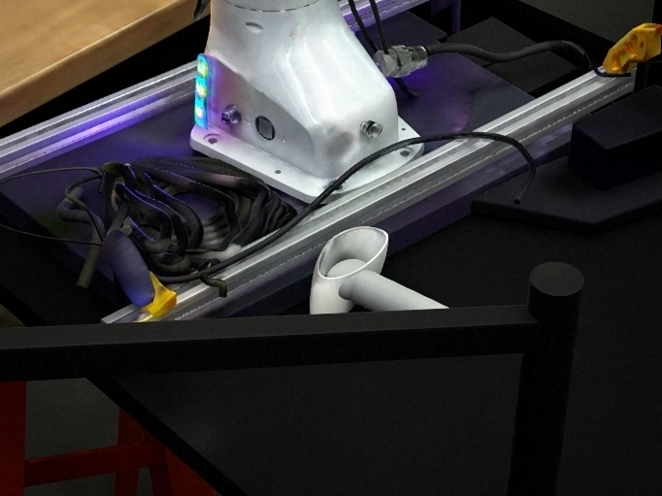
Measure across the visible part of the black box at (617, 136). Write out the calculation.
Physical size: about 7.0 cm
Edges: (607, 106), (633, 180)
Size in pixels = sqrt((633 - 607)^2 + (180 - 106)^2) = 78 px
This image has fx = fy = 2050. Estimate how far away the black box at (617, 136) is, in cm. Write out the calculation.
Distance = focal length * physical size / size in pixels = 2050 * 7.0 / 78 = 184.0 cm
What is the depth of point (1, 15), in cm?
206.3
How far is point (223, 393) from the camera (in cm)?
164.3
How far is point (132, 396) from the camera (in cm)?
164.1
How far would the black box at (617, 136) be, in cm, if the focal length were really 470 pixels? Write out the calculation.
Distance = focal length * physical size / size in pixels = 470 * 7.0 / 78 = 42.2 cm
